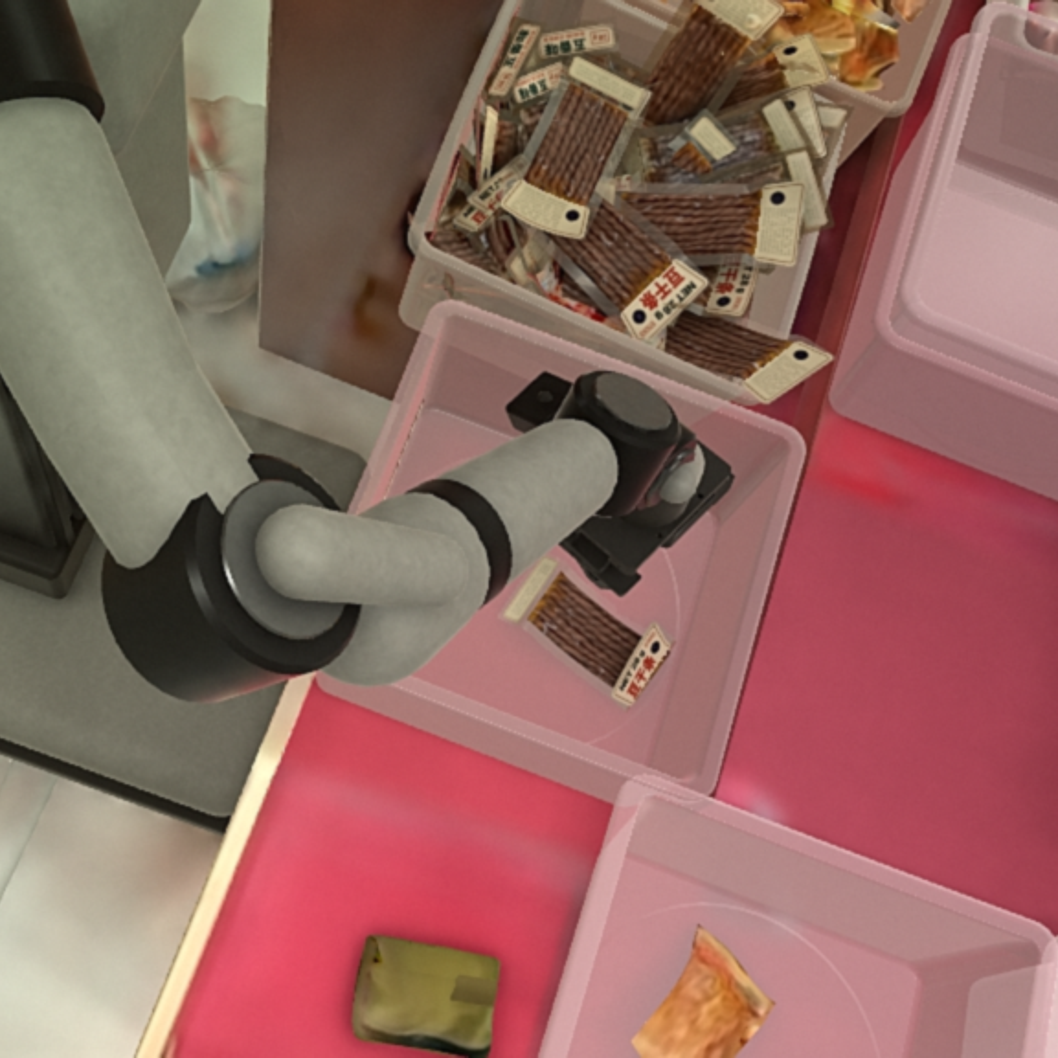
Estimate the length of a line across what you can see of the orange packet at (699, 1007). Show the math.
Real size ≈ 6.6 cm
Edges: (670, 990), (750, 1037)
Size in the image = √((750 − 670)² + (1037 − 990)²) = 93 px
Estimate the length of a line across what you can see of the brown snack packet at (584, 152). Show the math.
Real size ≈ 7.2 cm
Edges: (534, 129), (617, 168)
Size in the image = √((617 − 534)² + (168 − 129)²) = 92 px
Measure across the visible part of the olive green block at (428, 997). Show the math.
Real size ≈ 9.9 cm
Edges: (354, 985), (494, 1008)
Size in the image = √((494 − 354)² + (1008 − 985)²) = 142 px
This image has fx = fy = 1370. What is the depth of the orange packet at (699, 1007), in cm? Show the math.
Depth = focal length × real size ÷ size in the image = 1370 × 6.6 ÷ 93 = 97.2 cm
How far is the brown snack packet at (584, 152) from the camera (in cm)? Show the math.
Depth = focal length × real size ÷ size in the image = 1370 × 7.2 ÷ 92 = 107.2 cm
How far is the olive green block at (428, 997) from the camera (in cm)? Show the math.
Depth = focal length × real size ÷ size in the image = 1370 × 9.9 ÷ 142 = 95.5 cm
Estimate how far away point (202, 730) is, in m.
1.531
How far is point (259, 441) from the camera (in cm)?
166.4
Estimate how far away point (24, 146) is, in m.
0.491
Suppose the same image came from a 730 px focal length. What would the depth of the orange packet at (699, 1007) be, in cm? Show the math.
Depth = focal length × real size ÷ size in the image = 730 × 6.6 ÷ 93 = 51.8 cm
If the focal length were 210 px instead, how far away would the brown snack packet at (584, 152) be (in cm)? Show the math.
Depth = focal length × real size ÷ size in the image = 210 × 7.2 ÷ 92 = 16.4 cm
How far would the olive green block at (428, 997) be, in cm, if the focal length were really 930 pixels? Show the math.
Depth = focal length × real size ÷ size in the image = 930 × 9.9 ÷ 142 = 64.8 cm
